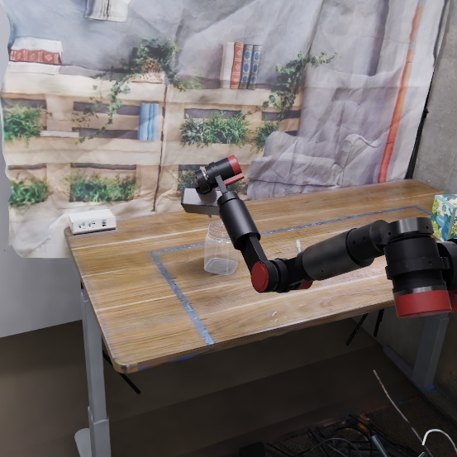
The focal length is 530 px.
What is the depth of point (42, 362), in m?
2.432
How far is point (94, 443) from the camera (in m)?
1.640
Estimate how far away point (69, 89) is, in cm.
156.2
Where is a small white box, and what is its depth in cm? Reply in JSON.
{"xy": [103, 222], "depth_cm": 170.3}
